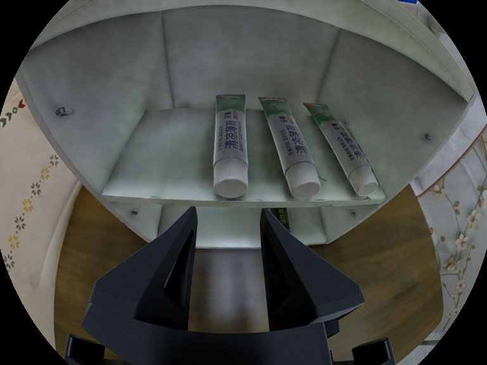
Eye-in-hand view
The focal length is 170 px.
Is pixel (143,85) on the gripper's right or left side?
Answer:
left
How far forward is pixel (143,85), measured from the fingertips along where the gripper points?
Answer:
156mm
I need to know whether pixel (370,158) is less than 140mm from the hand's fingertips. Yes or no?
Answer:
no
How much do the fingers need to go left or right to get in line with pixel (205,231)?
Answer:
left 50mm
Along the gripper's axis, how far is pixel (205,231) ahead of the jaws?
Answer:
101mm
